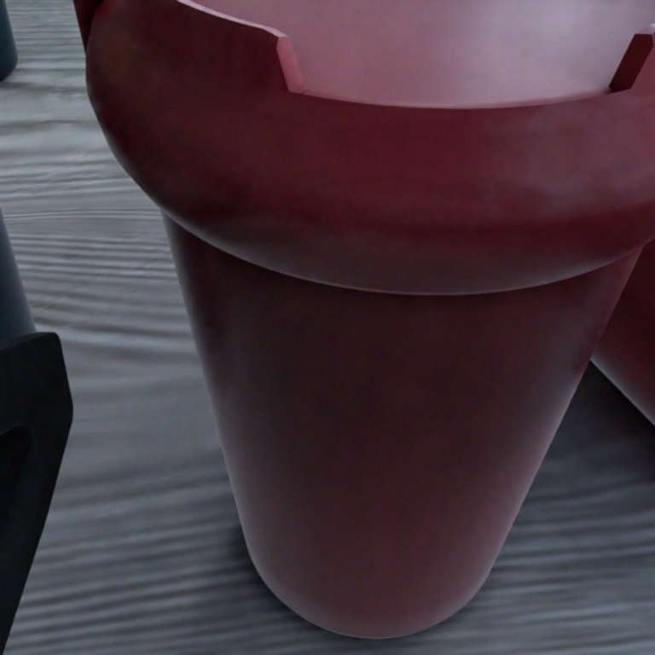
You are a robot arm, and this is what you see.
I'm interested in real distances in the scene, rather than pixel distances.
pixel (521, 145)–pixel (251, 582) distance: 0.138 m.
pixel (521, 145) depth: 0.068 m.
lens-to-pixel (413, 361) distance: 0.092 m.
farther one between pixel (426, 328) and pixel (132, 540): Pixel (132, 540).
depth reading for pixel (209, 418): 0.211 m.
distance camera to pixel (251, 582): 0.176 m.
